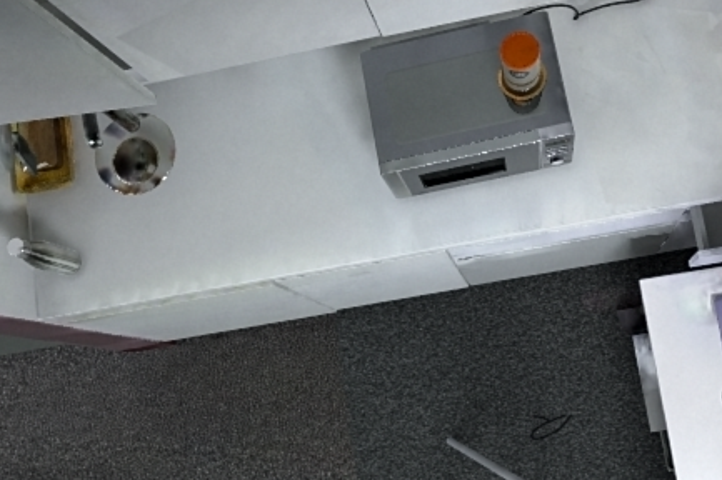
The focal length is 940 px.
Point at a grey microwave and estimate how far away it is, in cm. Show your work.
Position in the image: (457, 109)
Edges: (372, 125), (563, 84)
Size in pixels = √((563 - 372)² + (125 - 84)²) = 195 px
Physical size ≈ 43.2 cm
Depth = focal length × physical size / size in pixels = 940 × 43.2 / 195 = 208.2 cm
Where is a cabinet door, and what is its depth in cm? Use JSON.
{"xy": [292, 307], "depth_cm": 284.5}
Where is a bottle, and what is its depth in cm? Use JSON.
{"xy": [49, 255], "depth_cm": 227.3}
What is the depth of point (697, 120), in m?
2.25
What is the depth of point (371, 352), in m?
3.19
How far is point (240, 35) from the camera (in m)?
1.63
